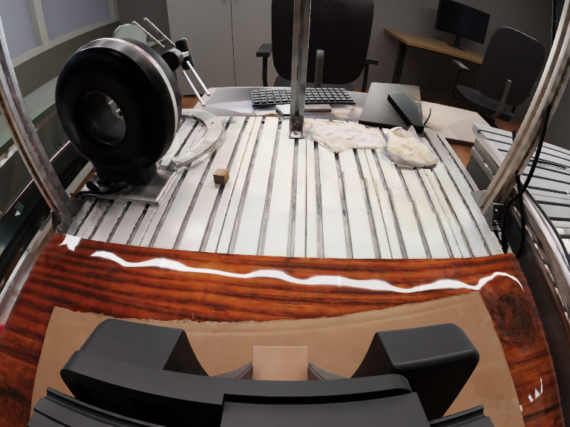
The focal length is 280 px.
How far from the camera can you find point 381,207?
429 millimetres

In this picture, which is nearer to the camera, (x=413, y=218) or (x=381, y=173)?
(x=413, y=218)

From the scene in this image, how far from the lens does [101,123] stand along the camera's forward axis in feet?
1.349

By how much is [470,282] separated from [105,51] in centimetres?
60.7

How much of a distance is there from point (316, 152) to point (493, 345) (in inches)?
18.22

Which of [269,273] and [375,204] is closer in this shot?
[269,273]

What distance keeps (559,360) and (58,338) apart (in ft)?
2.219

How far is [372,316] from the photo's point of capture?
29.4cm

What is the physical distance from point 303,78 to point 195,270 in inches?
15.91

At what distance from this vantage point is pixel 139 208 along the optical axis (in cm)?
42.0

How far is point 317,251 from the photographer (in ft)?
1.209

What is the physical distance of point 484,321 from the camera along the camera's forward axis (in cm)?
27.5

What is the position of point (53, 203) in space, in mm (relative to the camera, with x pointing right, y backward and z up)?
(-395, -362, 17)

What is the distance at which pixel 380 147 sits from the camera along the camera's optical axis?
1.811ft

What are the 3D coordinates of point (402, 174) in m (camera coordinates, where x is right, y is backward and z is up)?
(0.223, -0.494, 0.074)

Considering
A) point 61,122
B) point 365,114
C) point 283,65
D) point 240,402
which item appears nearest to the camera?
point 240,402

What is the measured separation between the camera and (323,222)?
0.405 metres
